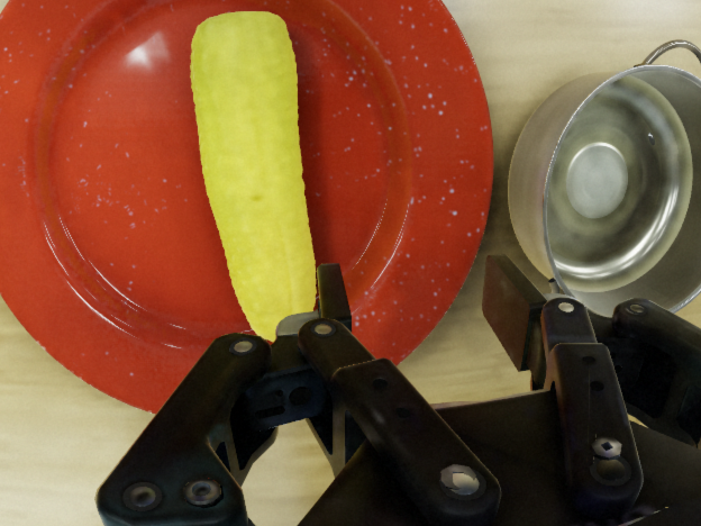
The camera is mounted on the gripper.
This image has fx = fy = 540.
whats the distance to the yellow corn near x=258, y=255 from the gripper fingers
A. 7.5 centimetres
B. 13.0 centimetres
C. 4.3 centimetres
A. 7.5 centimetres
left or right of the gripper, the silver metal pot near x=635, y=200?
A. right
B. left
A. right
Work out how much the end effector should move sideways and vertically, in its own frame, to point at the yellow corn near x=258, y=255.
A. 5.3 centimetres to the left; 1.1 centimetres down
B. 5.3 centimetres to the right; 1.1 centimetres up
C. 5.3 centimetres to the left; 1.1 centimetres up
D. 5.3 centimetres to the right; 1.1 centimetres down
A. 5.3 centimetres to the left; 1.1 centimetres down
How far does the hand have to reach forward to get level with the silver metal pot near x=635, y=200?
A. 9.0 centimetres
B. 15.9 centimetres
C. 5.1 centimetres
A. 9.0 centimetres
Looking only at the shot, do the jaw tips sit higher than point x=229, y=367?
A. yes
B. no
A. yes
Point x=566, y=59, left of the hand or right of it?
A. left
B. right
B. right
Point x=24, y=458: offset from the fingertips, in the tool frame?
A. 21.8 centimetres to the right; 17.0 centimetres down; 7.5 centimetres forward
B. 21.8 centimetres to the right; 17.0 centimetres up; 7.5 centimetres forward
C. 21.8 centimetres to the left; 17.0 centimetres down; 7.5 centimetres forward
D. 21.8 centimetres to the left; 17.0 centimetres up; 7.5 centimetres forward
C. 21.8 centimetres to the left; 17.0 centimetres down; 7.5 centimetres forward
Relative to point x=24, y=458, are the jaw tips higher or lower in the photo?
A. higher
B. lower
A. higher
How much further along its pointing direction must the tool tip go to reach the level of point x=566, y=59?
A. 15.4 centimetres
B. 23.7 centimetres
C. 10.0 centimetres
C. 10.0 centimetres
